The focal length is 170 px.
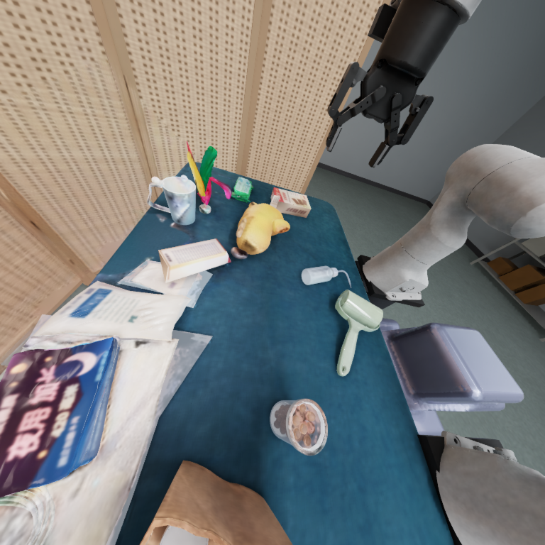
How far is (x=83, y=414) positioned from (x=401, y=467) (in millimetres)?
517

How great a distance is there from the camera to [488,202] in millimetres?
330

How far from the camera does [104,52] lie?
0.569 meters

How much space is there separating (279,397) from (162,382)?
20.7cm

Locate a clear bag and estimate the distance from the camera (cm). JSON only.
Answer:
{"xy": [141, 276], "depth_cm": 37.2}

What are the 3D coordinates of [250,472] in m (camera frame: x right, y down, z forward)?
(-0.034, 0.301, 0.255)

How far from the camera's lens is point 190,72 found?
701mm

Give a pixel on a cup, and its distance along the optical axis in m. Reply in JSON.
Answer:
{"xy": [182, 202], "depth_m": 0.441}

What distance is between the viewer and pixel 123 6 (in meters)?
0.533

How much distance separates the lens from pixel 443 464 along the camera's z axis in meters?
0.311

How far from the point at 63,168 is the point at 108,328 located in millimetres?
824

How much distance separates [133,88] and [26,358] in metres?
0.965

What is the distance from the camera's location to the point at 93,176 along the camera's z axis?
2.432 feet

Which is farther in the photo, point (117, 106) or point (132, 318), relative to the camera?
point (117, 106)

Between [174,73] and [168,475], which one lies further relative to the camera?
[174,73]

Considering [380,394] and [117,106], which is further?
[117,106]

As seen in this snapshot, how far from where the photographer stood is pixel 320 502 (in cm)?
25.7

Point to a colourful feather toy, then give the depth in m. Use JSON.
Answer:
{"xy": [201, 184], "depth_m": 0.496}

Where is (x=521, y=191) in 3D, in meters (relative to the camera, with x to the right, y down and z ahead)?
(0.426, -0.138, 0.290)

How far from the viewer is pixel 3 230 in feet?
2.023
